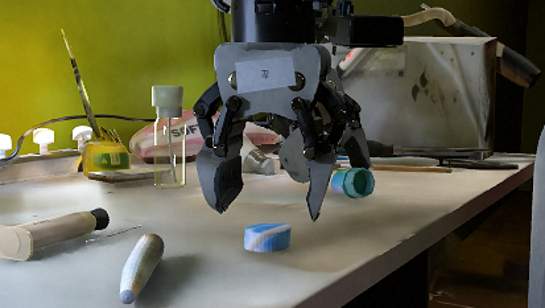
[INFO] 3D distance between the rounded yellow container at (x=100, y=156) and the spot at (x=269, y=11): 40 cm
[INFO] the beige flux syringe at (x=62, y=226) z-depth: 50 cm
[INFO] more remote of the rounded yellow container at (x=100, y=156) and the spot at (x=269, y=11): the rounded yellow container at (x=100, y=156)
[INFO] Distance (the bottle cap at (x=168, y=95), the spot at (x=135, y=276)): 34 cm
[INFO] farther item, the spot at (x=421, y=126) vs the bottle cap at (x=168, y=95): the spot at (x=421, y=126)
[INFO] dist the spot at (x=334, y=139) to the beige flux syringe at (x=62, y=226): 19 cm
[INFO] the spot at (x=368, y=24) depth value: 66 cm
